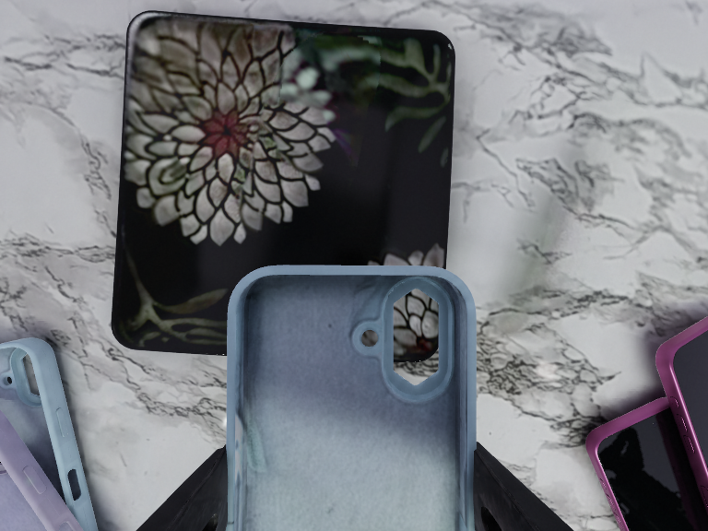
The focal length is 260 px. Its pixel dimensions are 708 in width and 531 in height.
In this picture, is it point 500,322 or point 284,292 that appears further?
point 500,322

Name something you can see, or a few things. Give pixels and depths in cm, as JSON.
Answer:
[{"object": "light blue phone case", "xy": [286, 464], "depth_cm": 8.8}]

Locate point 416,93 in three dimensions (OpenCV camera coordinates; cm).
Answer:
(3.9, -10.7, 16.3)

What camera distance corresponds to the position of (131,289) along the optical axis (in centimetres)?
15.4

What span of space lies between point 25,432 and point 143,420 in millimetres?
72

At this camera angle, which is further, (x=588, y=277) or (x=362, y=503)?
(x=588, y=277)

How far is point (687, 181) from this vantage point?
0.184 meters

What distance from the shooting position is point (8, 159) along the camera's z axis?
0.572ft

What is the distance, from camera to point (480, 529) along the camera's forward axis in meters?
0.074

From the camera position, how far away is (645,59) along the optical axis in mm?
183

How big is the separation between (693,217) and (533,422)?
183mm

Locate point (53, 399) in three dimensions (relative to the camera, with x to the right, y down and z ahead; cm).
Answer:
(-18.9, 8.5, 16.5)

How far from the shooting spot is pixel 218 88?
0.545 ft

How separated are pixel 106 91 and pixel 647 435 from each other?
423mm

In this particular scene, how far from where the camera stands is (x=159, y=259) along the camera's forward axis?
0.160 metres

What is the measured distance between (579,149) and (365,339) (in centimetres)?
19.7

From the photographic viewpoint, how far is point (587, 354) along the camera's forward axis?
182 mm
